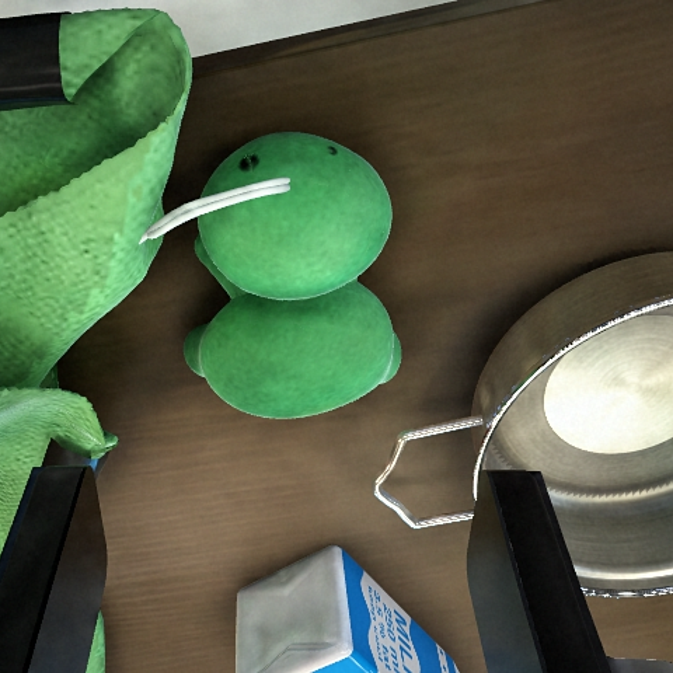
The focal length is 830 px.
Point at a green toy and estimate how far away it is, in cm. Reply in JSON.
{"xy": [330, 225], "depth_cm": 16.3}
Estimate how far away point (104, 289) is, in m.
0.172
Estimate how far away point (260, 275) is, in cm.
16.9
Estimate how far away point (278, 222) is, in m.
0.163
